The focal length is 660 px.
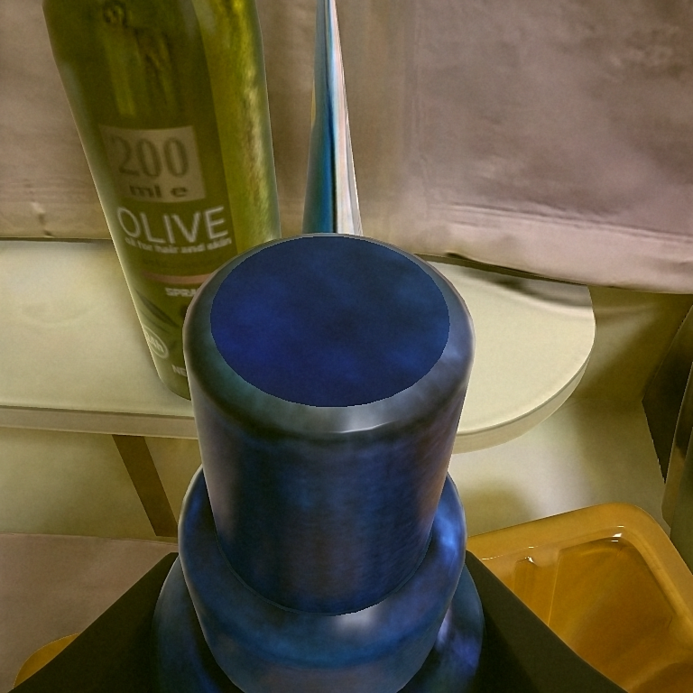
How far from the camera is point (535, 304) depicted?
0.826 feet

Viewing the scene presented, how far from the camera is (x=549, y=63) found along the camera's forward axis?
20.4 cm

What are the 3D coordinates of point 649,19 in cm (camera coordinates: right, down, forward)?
(8.7, -9.4, 19.0)

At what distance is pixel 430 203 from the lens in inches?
9.61

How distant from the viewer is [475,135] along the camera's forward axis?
0.224 meters

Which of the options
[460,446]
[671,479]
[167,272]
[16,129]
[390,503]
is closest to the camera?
[390,503]

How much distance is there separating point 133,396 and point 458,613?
17.0 cm

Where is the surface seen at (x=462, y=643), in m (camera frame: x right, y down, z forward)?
(0.013, 0.033, 0.073)

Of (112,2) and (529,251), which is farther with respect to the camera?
(529,251)

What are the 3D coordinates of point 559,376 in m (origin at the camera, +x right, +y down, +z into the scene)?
(0.073, 0.010, 0.226)

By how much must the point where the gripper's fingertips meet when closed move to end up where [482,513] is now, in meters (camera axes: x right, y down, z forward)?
(0.066, 0.039, 0.195)

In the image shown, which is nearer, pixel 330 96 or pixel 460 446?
pixel 330 96

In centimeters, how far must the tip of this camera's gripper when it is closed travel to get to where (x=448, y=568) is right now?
5.4

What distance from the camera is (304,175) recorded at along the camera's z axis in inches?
9.50

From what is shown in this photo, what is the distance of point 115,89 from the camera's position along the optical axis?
140 mm

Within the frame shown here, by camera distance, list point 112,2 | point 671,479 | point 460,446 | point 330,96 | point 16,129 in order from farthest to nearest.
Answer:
1. point 671,479
2. point 16,129
3. point 460,446
4. point 330,96
5. point 112,2

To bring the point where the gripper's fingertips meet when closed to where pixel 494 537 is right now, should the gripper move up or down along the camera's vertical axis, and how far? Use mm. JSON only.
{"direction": "down", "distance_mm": 27}

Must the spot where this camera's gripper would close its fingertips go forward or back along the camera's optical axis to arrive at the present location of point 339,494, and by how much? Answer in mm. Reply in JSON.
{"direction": "back", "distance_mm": 67}

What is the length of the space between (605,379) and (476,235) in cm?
13.0

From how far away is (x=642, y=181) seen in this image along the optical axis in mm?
227

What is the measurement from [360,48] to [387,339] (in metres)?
0.192

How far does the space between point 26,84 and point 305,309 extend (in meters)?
0.234

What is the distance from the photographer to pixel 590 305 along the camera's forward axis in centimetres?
25.1

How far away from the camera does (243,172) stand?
163mm

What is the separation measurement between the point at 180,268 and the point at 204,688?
0.405ft

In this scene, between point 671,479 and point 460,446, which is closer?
point 460,446

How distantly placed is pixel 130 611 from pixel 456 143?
0.190m
